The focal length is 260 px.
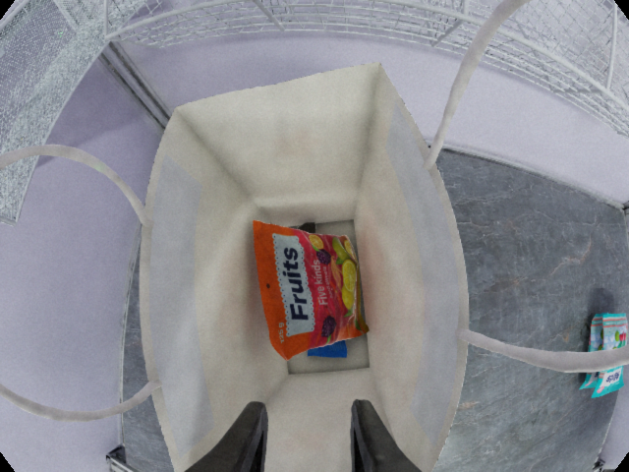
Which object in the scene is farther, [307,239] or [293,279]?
[307,239]

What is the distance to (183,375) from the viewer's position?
4.45 inches

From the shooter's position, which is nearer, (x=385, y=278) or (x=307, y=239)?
(x=385, y=278)

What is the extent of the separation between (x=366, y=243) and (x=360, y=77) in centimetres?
19.7

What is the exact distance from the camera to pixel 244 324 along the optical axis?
224 millimetres

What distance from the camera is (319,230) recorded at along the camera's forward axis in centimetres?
37.3

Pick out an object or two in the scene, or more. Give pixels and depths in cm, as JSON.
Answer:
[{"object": "orange snack bag", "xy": [313, 301], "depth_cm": 25.2}, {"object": "long white wire basket", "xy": [437, 10], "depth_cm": 8.3}, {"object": "mesh basket", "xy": [90, 64], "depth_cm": 13.4}]

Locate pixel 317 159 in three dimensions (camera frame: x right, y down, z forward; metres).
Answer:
(0.003, -0.060, 0.200)

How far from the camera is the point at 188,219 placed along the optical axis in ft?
0.482

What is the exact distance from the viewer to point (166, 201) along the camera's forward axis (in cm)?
12.4

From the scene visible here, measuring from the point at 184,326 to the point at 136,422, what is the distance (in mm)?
425

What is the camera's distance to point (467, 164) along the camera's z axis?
0.387 meters

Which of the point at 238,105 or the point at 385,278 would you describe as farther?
the point at 385,278

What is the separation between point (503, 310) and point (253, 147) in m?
0.412

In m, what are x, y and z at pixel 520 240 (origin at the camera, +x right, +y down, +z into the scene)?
(0.348, 0.007, 0.349)

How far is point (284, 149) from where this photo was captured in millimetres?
177

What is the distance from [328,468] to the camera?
9.4cm

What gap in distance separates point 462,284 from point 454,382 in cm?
3.9
